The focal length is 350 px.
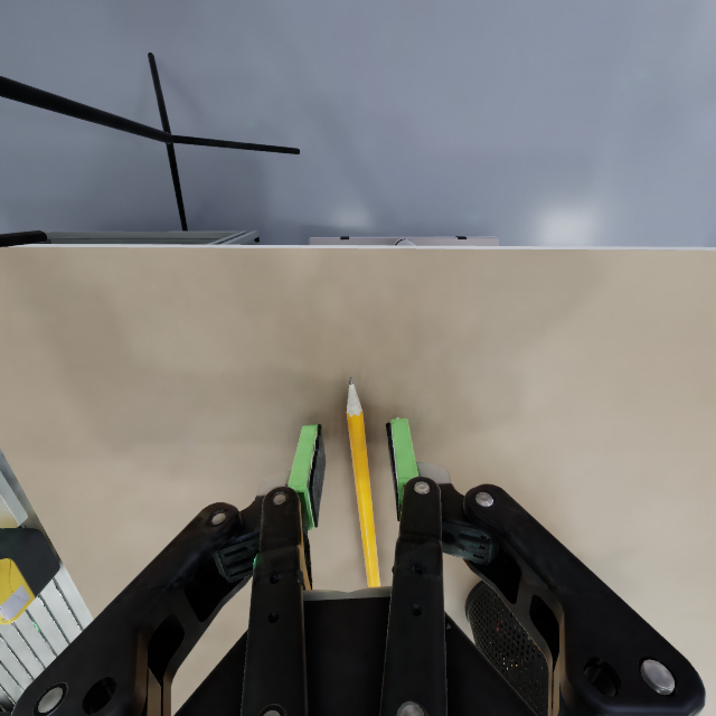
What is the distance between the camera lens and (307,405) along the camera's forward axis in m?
0.162

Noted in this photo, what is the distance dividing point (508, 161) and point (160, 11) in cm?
87.9

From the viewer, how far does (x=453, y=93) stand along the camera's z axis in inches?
32.85

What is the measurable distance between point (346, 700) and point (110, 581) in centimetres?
22.9

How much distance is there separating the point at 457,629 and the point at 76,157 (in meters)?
1.255

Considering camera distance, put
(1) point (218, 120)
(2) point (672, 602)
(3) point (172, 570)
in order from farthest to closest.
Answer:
1. (1) point (218, 120)
2. (2) point (672, 602)
3. (3) point (172, 570)

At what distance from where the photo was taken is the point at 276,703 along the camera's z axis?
0.064 metres

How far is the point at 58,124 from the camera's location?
87.0 centimetres

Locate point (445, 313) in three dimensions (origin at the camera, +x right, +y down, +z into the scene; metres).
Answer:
(0.036, -0.018, 0.143)

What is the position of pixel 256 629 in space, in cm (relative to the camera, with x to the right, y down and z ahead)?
(-2.2, 5.9, 7.6)

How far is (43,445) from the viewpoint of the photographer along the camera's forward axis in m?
0.174

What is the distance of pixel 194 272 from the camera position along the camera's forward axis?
0.137 metres

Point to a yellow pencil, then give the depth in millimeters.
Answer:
(361,476), 171 millimeters

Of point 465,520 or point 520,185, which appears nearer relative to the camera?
point 465,520

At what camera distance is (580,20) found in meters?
0.776

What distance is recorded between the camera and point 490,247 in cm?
14.3

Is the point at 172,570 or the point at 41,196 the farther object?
the point at 41,196

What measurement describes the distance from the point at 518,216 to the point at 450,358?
971mm
